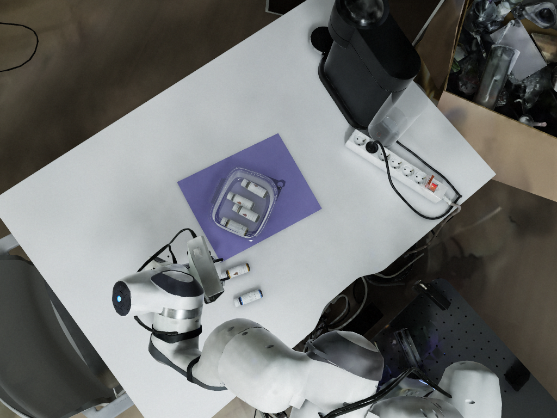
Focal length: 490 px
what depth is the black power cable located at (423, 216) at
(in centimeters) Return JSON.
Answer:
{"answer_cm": 143}
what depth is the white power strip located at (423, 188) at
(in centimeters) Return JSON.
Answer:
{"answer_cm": 142}
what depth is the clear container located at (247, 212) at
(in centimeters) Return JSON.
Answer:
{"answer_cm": 132}
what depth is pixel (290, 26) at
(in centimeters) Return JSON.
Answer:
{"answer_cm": 154}
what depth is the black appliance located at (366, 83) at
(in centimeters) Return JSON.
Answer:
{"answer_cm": 131}
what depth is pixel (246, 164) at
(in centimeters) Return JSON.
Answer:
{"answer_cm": 141}
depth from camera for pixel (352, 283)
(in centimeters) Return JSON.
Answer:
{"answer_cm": 212}
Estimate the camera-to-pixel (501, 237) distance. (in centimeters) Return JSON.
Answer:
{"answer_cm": 226}
